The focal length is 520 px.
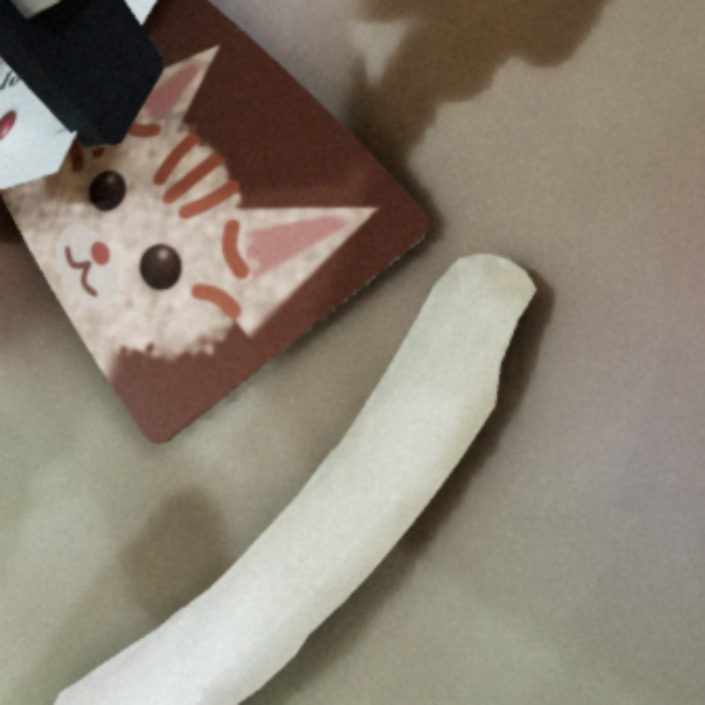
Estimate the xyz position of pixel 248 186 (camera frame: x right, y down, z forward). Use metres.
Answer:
(-0.023, -0.037, 0.110)

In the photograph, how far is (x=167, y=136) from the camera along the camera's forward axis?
112mm

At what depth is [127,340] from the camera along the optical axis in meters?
0.109

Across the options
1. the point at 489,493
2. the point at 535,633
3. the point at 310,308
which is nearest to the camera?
the point at 535,633

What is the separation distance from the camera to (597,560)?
6.7cm

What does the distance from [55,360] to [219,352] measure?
4.9 centimetres

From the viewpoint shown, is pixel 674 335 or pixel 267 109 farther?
pixel 267 109

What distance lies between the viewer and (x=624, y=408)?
0.077 metres

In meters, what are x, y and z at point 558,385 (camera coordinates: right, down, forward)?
(0.037, 0.006, 0.088)

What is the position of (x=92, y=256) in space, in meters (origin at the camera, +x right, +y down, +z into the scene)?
(-0.061, -0.022, 0.111)

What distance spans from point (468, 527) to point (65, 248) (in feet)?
0.356

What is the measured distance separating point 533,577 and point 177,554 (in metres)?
0.070

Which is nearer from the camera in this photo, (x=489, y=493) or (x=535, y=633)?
(x=535, y=633)

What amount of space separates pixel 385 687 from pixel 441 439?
4.0cm

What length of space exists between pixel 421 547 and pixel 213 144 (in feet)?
0.317

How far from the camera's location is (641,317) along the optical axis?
8.0 centimetres

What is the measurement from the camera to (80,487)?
10.8 centimetres

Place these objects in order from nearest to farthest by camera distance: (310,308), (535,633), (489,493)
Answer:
(535,633)
(489,493)
(310,308)

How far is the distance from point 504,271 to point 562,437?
0.109ft

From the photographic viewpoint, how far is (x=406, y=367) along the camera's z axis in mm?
106

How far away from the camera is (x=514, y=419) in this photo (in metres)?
0.091

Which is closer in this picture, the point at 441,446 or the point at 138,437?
the point at 441,446

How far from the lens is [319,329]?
0.369 feet
